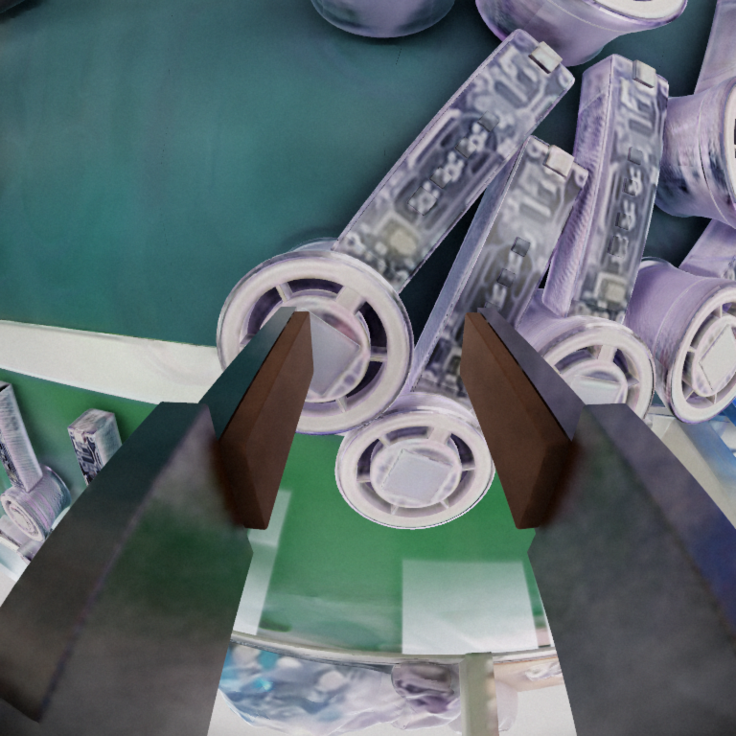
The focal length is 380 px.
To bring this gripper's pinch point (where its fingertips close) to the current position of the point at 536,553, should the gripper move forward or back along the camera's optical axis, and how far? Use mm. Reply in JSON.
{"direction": "back", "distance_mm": 39}

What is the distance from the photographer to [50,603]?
0.015 meters

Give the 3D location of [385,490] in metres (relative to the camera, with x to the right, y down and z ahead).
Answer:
(0.006, 0.045, 0.134)

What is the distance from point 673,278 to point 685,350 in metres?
0.035

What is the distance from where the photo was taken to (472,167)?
0.098 metres

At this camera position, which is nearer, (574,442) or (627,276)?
(574,442)

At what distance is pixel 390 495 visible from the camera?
0.448 ft

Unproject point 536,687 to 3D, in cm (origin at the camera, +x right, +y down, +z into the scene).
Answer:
(36.3, 69.0, 56.0)

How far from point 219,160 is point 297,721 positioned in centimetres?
63.6

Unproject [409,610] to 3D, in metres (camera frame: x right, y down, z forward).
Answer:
(0.042, 0.245, 0.329)

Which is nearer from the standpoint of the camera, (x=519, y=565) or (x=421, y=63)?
(x=421, y=63)

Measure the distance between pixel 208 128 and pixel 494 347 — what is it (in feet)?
0.458

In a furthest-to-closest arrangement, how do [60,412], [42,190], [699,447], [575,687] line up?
1. [60,412]
2. [699,447]
3. [42,190]
4. [575,687]

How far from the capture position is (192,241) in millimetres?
148

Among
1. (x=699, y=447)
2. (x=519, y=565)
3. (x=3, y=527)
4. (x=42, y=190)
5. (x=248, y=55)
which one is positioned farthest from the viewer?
(x=3, y=527)

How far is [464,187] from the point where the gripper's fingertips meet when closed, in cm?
5.6

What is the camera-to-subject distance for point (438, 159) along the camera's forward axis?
0.319 feet

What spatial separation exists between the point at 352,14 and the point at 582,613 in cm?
15.2

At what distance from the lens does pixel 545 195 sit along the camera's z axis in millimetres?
103

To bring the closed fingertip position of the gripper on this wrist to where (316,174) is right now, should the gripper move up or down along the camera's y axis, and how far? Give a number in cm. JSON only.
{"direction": "up", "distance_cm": 6.8}

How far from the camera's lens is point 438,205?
0.103m

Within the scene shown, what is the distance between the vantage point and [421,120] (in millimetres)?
119

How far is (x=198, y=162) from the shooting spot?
0.130m

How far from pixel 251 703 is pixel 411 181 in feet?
1.994

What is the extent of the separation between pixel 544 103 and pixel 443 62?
4.5 cm

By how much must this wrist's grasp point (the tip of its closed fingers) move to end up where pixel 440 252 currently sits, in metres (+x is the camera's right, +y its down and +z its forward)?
(0.025, -0.041, 0.062)

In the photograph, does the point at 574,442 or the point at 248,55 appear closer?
the point at 574,442
